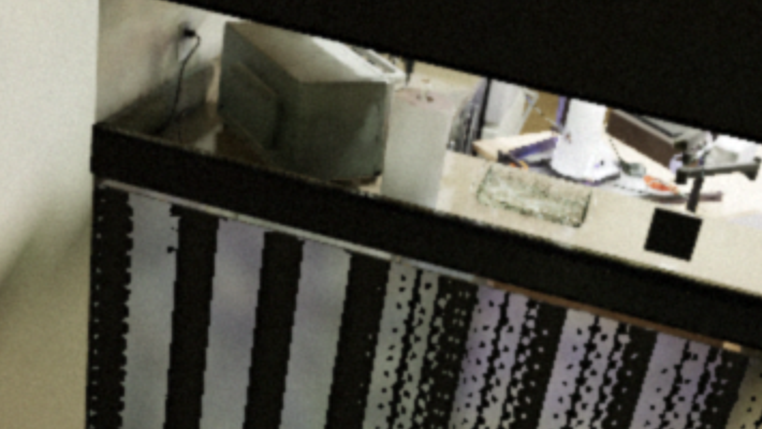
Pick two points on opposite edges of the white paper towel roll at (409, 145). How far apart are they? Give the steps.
Real size ~ 13.0 cm
Endpoints: (388, 141), (446, 152)
Size in the image = sqrt((446 - 388)**2 + (152 - 141)**2) = 59 px
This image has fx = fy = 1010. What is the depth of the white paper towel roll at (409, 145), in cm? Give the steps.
Distance from the camera = focal length * real size / size in the image = 1010 * 13.0 / 59 = 222.5 cm
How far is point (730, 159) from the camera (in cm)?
287.7
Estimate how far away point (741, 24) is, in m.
1.94
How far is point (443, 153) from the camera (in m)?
2.28
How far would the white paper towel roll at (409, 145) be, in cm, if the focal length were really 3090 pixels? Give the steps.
Distance from the camera = focal length * real size / size in the image = 3090 * 13.0 / 59 = 680.8 cm
